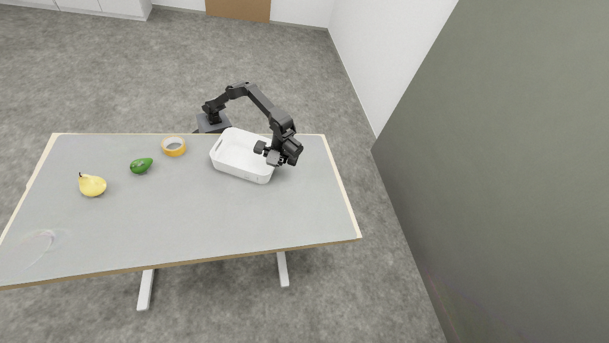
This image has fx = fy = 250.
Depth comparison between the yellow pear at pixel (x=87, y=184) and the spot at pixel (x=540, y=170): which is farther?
The spot at pixel (x=540, y=170)
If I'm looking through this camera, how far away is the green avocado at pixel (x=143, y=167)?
1.004m
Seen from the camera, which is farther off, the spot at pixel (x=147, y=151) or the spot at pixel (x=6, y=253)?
The spot at pixel (x=147, y=151)
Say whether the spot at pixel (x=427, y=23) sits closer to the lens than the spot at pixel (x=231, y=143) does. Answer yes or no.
No
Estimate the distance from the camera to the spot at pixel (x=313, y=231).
1.027m
